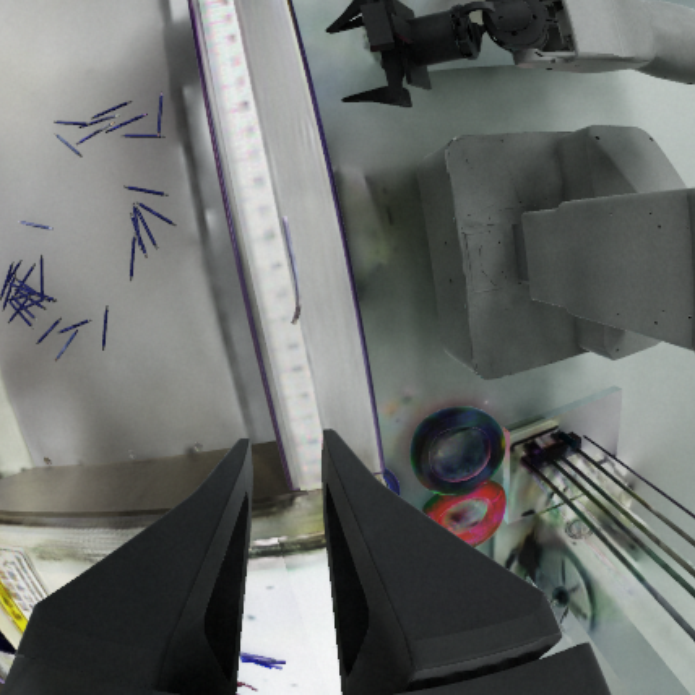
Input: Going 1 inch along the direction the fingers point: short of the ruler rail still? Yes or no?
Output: yes
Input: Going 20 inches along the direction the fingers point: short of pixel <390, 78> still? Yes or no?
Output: no
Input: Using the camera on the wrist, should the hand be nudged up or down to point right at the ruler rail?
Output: up
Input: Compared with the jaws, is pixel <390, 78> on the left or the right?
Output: right
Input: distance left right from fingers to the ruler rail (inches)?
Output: 0.3 left
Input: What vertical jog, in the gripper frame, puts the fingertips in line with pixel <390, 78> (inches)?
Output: 5.9 up
